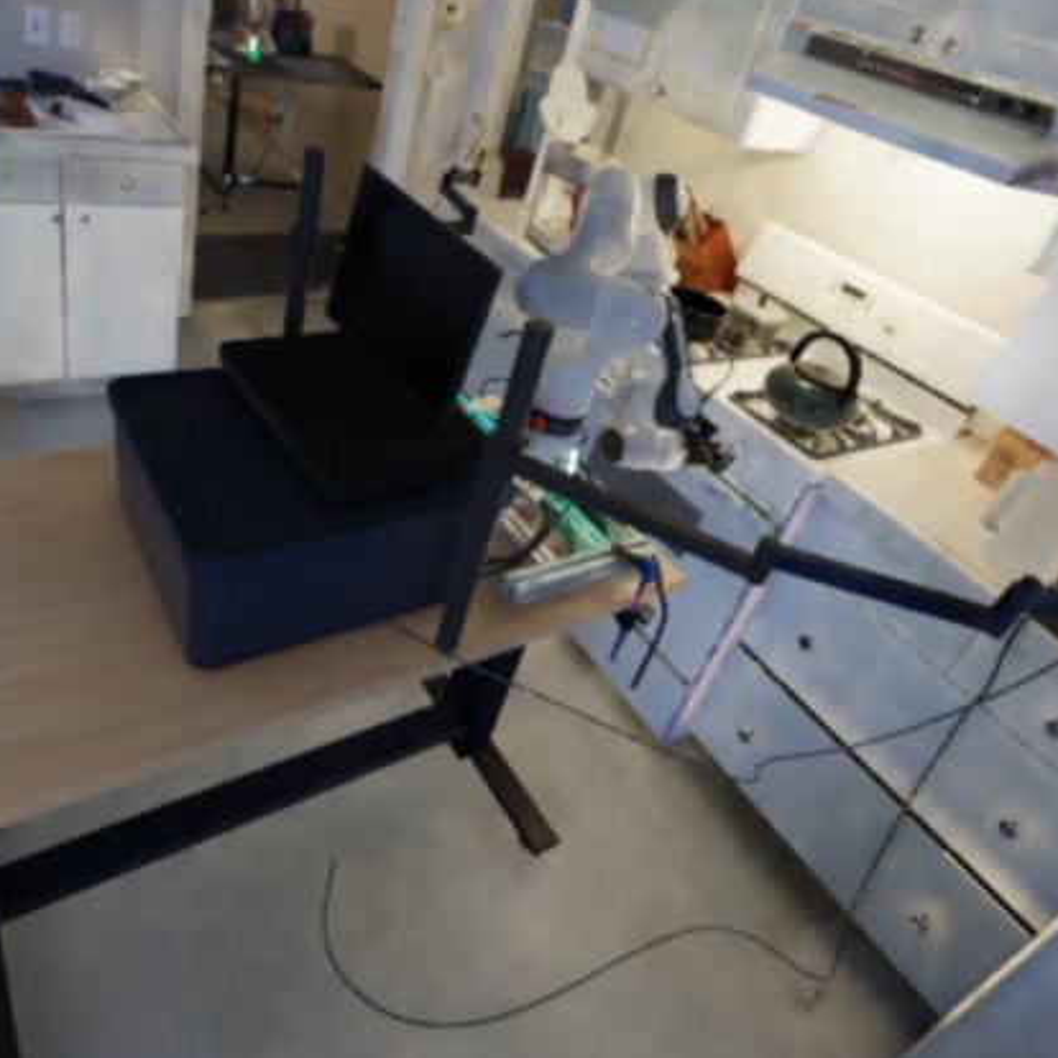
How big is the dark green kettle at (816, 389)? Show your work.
True span: about 20.9 cm
Edge pixels: (787, 421), (856, 347)
Apparent span = sqrt((856 - 787)^2 + (421 - 347)^2) = 101 px
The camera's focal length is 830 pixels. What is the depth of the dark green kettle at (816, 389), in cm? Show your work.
Distance from the camera = focal length * true span / apparent span = 830 * 20.9 / 101 = 171.8 cm
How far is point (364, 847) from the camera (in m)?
1.79
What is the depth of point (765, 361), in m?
2.21
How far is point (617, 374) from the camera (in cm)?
213.3
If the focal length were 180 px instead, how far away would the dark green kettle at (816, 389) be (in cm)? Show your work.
Distance from the camera = focal length * true span / apparent span = 180 * 20.9 / 101 = 37.2 cm
